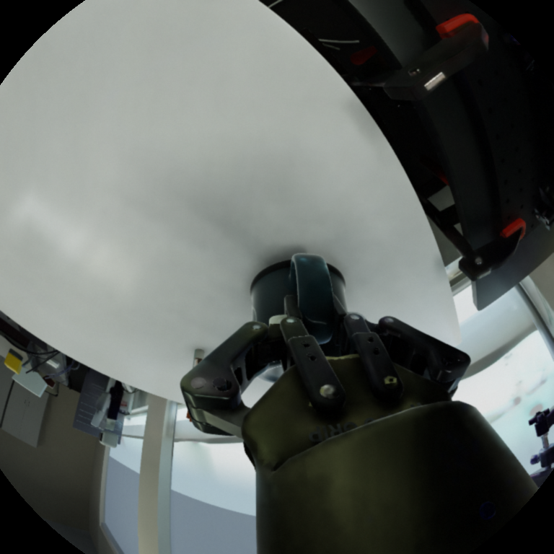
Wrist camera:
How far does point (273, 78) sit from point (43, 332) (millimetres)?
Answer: Estimated: 648 mm.
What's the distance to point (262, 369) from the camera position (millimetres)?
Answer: Depth: 119 mm.
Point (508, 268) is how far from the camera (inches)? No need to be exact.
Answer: The camera is 9 in from point (508, 268).
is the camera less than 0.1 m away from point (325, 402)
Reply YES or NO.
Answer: YES
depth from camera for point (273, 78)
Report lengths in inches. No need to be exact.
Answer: The depth is 5 in.
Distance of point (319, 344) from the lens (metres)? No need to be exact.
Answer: 0.16 m, roughly.
